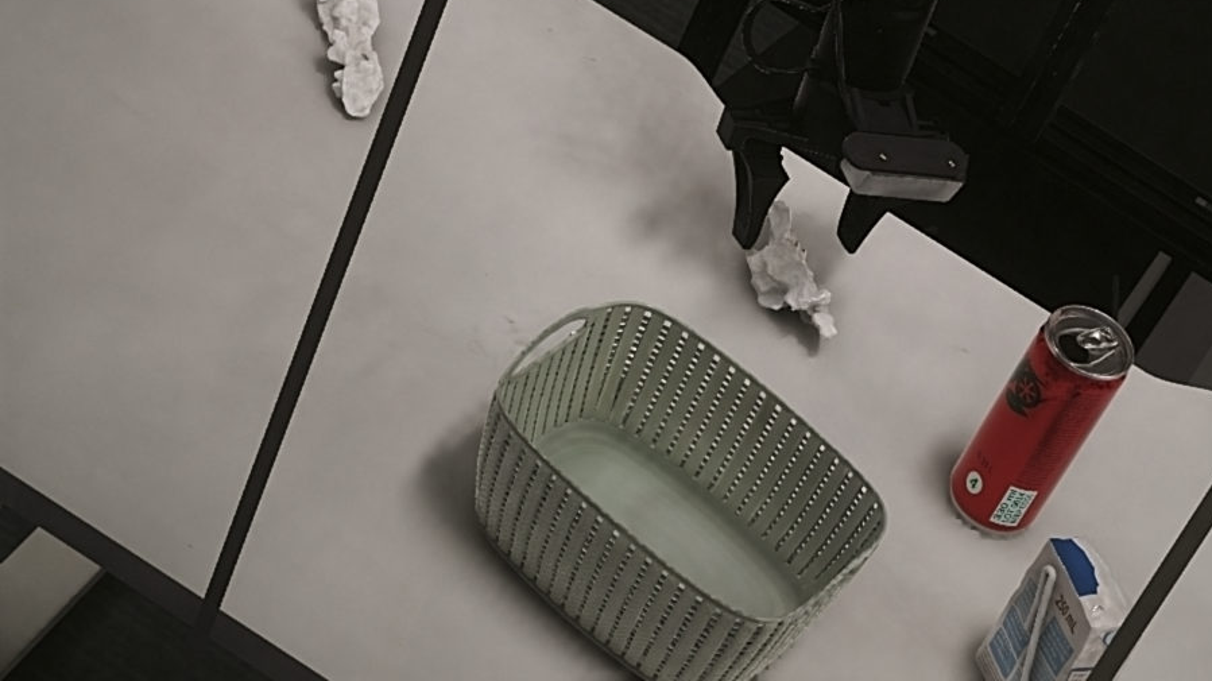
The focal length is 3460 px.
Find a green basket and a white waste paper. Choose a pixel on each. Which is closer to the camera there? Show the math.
Green basket: pixel (596, 546), depth: about 183.7 cm
White waste paper: pixel (789, 275), depth: about 211.3 cm
Comparison: 183.7 < 211.3
Closer to the camera: green basket
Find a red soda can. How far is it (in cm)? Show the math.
Pixel: (991, 490)
Opposite edges: (972, 524), (1107, 315)
Size in the image = sqrt((1107 - 972)^2 + (524 - 315)^2) = 249 px
True size: about 15.2 cm
Depth = focal length * true size / size in the image = 3460 * 15.2 / 249 = 211.2 cm
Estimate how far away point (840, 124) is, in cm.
203.5
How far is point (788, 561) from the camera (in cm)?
196.4
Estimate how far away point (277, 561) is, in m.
1.853
